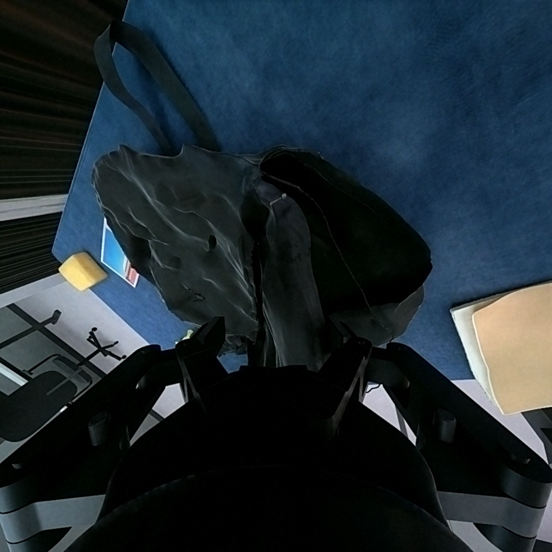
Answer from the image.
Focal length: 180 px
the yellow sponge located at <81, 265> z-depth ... 38.0 centimetres
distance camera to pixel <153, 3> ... 16.3 centimetres
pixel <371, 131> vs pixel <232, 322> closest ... pixel <371, 131>
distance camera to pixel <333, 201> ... 15.2 centimetres
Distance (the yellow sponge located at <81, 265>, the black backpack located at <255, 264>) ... 45.2 centimetres
